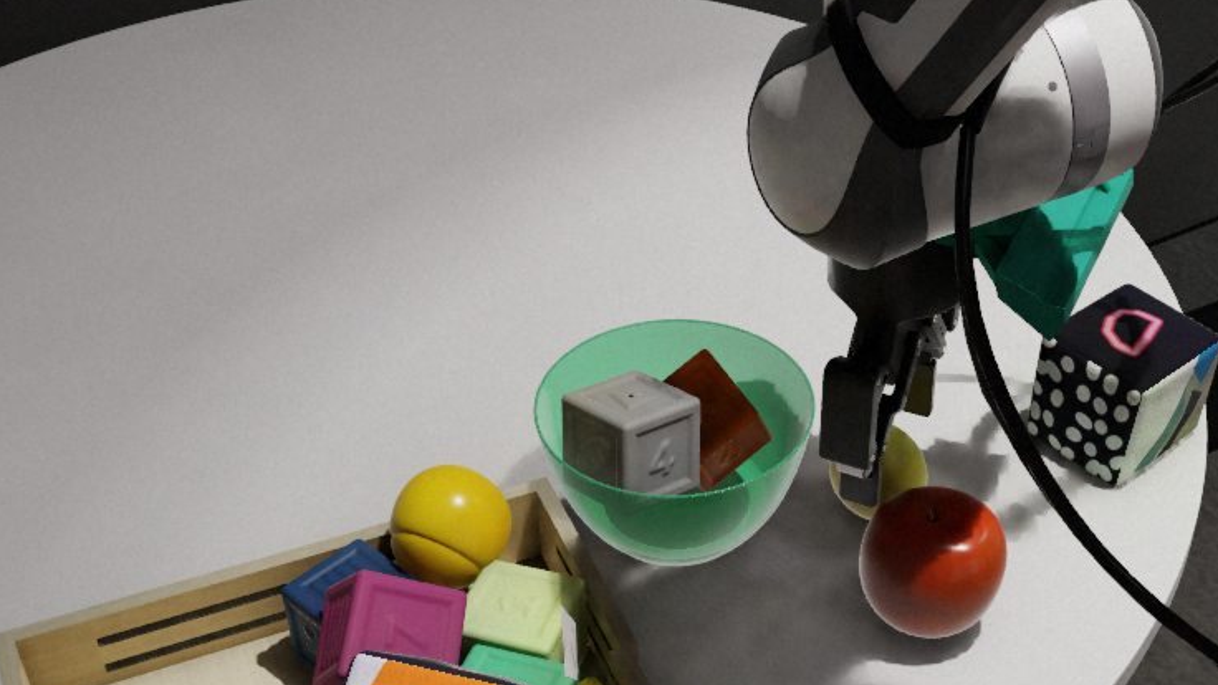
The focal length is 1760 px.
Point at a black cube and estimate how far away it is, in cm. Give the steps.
Location: (1109, 417)
Opposite edges: (1073, 461), (1165, 304)
Apparent size = √((1165 − 1073)² + (461 − 304)²) = 182 px
Real size ≈ 10.8 cm
Distance = focal length × real size ÷ apparent size = 1760 × 10.8 ÷ 182 = 104.4 cm
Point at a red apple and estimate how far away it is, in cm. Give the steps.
Location: (930, 551)
Opposite edges: (922, 636), (943, 486)
Apparent size = √((943 − 922)² + (636 − 486)²) = 151 px
Real size ≈ 7.9 cm
Distance = focal length × real size ÷ apparent size = 1760 × 7.9 ÷ 151 = 92.1 cm
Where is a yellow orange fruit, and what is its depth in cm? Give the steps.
Location: (445, 550)
Opposite edges: (404, 570), (492, 481)
Apparent size = √((492 − 404)² + (570 − 481)²) = 125 px
Real size ≈ 6.2 cm
Distance = focal length × real size ÷ apparent size = 1760 × 6.2 ÷ 125 = 87.3 cm
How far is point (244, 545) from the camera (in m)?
0.98
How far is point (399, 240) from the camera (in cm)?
121.2
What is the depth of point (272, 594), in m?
0.91
